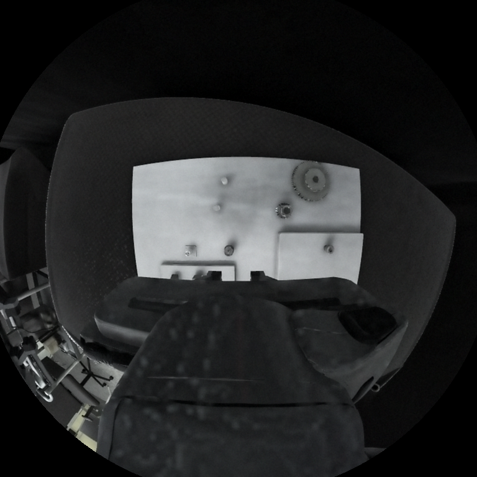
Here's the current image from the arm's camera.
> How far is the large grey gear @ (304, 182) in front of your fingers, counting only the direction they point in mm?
57 millimeters
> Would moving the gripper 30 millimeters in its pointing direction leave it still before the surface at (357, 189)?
yes
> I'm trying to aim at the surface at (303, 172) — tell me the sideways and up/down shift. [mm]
right 97 millimeters, then up 130 millimeters
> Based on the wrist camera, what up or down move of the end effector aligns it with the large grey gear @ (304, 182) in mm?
up 114 millimeters
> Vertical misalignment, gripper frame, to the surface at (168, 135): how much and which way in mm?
up 200 millimeters
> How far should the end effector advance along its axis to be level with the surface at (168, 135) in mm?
80 millimeters
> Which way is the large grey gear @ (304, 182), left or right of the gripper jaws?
right
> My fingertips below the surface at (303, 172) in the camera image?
yes
